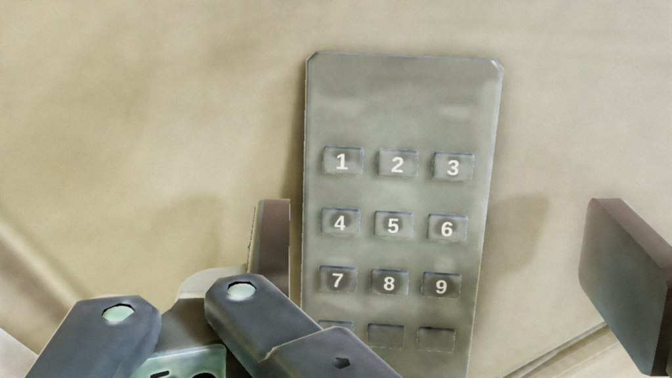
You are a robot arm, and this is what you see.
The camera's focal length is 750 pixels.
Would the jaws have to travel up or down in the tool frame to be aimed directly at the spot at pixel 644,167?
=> up
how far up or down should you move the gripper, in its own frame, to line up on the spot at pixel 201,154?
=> up: 1.2cm
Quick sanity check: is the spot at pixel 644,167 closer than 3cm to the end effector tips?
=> nope
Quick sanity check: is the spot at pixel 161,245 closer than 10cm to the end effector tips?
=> yep
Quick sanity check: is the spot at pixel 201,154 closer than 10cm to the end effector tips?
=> yep
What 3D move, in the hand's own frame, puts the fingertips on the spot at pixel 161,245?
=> left: 6.8cm, down: 1.6cm, forward: 2.3cm
